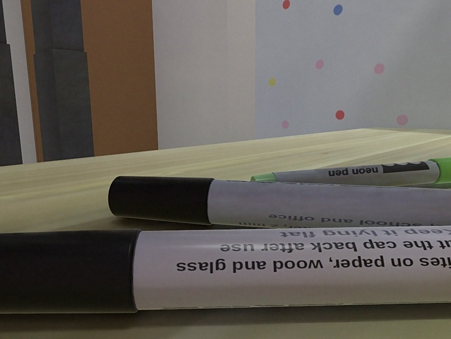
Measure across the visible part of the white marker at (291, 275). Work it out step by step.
Physical span ≈ 1.5 cm
Opposite edges: (291, 228), (292, 306)
Span in pixels = sqrt((292 - 291)^2 + (306 - 228)^2) = 78 px
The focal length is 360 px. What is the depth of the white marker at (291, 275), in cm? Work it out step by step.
Distance = focal length * physical span / span in pixels = 360 * 1.5 / 78 = 6.9 cm
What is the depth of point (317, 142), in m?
0.43
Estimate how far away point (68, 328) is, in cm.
7.1
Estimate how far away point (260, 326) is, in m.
0.07
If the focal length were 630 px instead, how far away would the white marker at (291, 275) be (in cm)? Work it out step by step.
Distance = focal length * physical span / span in pixels = 630 * 1.5 / 78 = 12.1 cm
